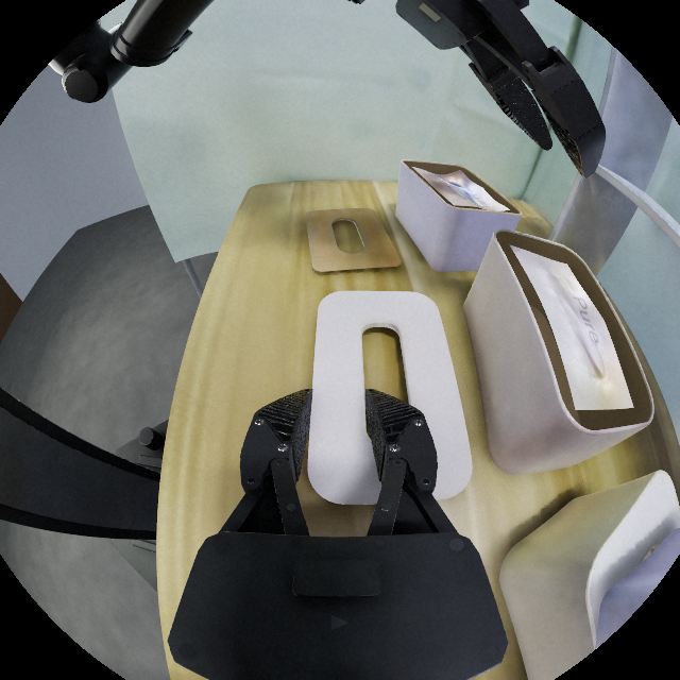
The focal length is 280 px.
the camera and the spot at (333, 370) less than 310 mm apart? (Y/N)
Y
Along the viewing direction, how far away is the cream tissue box near (542, 402)? (Unit: mm)
Looking through the camera, the cream tissue box near (542, 402) is about 121 mm away.
How far is the spot at (146, 525) from where the picture was taken? (Unit: mm)
The spot at (146, 525) sits 337 mm from the camera.
How far back from the lens is the spot at (205, 232)? (Unit: mm)
The estimated depth of the spot at (205, 232) from the camera is 537 mm.
hey which is further back, the spot at (341, 360) or the spot at (337, 75)
Comparing the spot at (341, 360) with the spot at (337, 75), the object at greater depth is the spot at (337, 75).
I wonder if the spot at (425, 99) is further away from the camera than the spot at (100, 486). (Y/N)
Y
